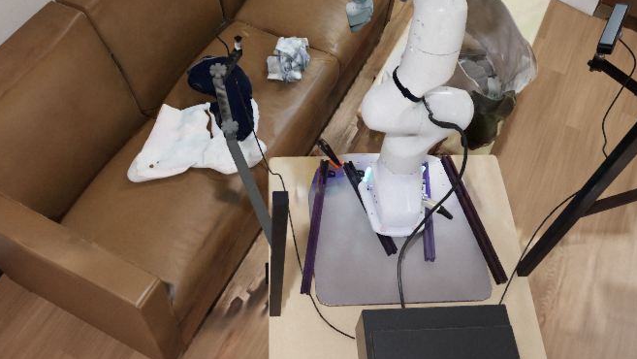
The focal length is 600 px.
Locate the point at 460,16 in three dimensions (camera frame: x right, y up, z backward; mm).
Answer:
(271, 314, -1156)

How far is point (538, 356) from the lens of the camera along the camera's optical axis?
1487mm

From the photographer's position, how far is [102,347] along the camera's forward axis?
6.967 ft

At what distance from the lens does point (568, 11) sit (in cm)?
327.6

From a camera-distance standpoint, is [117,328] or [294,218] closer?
[294,218]

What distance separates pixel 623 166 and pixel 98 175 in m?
1.565

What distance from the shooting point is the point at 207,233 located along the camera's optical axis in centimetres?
189.3

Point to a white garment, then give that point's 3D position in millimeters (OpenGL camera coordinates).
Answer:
(179, 129), at (-491, 177, -2103)

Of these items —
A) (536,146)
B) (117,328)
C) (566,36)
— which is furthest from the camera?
(566,36)

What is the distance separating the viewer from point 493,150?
273.1 centimetres

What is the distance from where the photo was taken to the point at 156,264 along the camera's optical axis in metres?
1.828

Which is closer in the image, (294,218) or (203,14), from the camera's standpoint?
(294,218)

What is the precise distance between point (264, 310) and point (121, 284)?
801mm

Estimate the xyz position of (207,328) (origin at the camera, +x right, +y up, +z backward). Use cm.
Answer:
(-40.7, -54.7, -219.2)

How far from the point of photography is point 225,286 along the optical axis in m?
2.283

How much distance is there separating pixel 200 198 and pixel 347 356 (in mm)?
769

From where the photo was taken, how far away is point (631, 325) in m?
2.332

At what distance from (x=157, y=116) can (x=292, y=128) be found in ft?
1.594

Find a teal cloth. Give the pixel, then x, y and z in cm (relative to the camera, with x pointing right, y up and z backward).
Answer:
(356,8), at (11.6, 52.5, -183.7)
